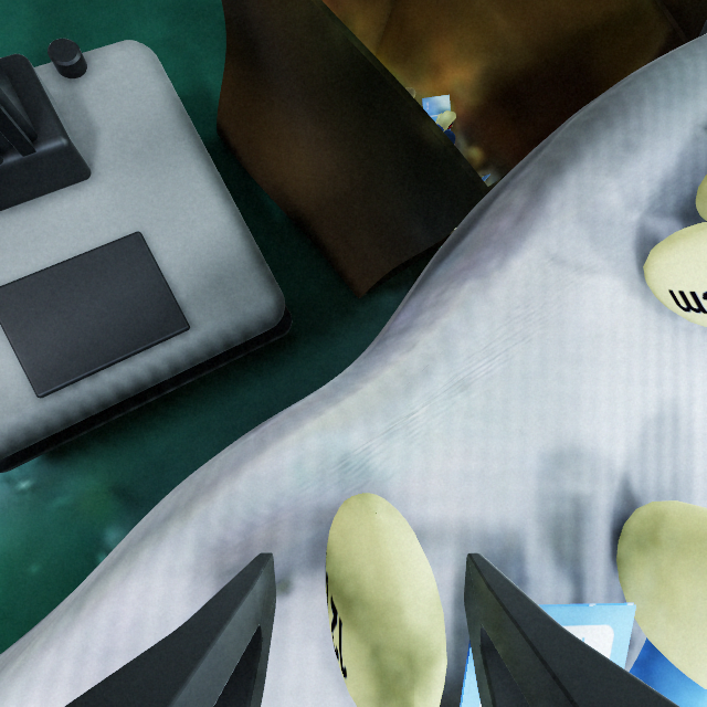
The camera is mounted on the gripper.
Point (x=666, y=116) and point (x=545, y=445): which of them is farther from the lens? point (x=666, y=116)
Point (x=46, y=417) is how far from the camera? approximately 58.3 centimetres
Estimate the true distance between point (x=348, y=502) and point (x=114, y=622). approximately 6.6 centimetres
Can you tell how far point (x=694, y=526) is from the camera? approximately 11.8 centimetres
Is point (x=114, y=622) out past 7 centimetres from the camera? yes
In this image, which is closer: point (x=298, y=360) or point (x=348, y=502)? point (x=348, y=502)
